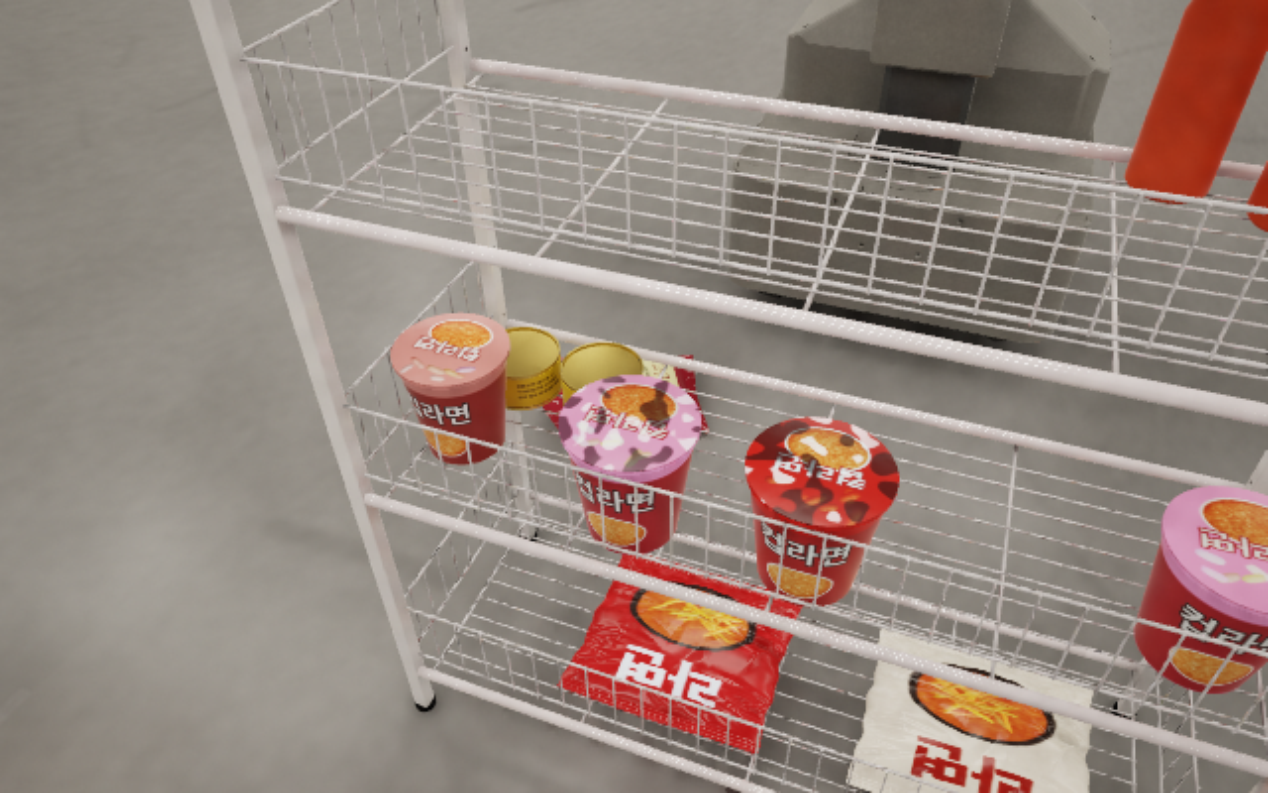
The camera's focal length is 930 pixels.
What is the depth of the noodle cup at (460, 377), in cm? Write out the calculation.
Actual size ≈ 8.8 cm
Edge pixels: (396, 373), (506, 380)
Size in pixels = √((506 − 396)² + (380 − 373)²) = 110 px
Depth = focal length × actual size ÷ size in pixels = 930 × 8.8 ÷ 110 = 74.4 cm
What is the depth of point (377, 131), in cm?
205.6
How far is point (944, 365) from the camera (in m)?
1.404
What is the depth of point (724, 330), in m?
1.481
